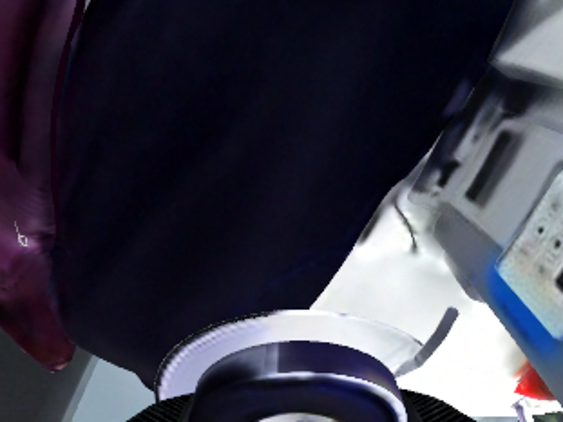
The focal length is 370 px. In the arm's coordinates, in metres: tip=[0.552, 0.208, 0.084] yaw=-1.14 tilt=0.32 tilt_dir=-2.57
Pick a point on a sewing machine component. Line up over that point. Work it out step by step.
Sewing machine component: at (558, 24)
Spot straight below the gripper: (292, 346)
Gap right in the picture ≈ 0.156 m
Gap up in the picture ≈ 0.174 m
Picture right, in the arm's axes = (cos(yaw), sin(yaw)) = (cos(-1.14), sin(-1.14)) = (0.418, -0.909)
Picture up, in the arm's axes = (-sin(yaw), cos(yaw)) = (0.909, 0.418)
Move = gap right × picture right + gap up × picture up = 0.156 × (0.418, -0.909) + 0.174 × (0.909, 0.418) = (0.223, -0.069) m
New position = tip + move = (0.552, 0.208) + (0.223, -0.069) = (0.775, 0.139) m
Distance to move = √(0.223² + (-0.069)²) = 0.233 m
Lined up already (within 0.02 m)? 0.233 ≥ 0.02, so no
